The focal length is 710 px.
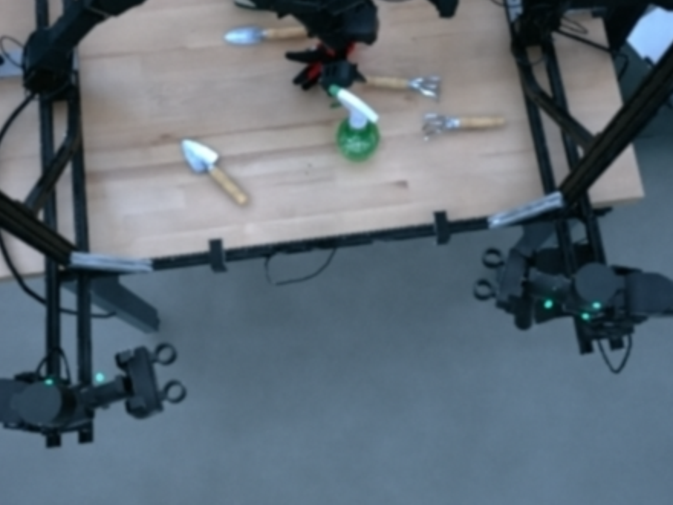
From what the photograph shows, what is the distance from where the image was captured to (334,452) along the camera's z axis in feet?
6.733

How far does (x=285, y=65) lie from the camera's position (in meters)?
1.391

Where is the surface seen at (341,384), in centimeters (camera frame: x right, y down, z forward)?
(1.6, 39.3, 210.3)

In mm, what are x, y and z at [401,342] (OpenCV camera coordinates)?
(196, 270, 2133)

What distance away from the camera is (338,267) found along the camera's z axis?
2.199 meters

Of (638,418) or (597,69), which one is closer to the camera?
(597,69)

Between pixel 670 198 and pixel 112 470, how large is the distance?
6.225ft

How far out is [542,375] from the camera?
2.097 meters

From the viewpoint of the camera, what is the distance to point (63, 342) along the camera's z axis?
7.070ft

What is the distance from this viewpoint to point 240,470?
2.045 metres

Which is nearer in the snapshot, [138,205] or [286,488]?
[138,205]

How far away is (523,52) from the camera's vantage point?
1367 millimetres

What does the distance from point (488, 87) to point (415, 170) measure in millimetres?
226

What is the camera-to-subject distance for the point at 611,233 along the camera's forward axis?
7.250 feet

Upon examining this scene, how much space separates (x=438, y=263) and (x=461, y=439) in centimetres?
53.1

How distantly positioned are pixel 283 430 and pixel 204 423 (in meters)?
0.234

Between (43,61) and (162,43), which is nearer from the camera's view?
(43,61)
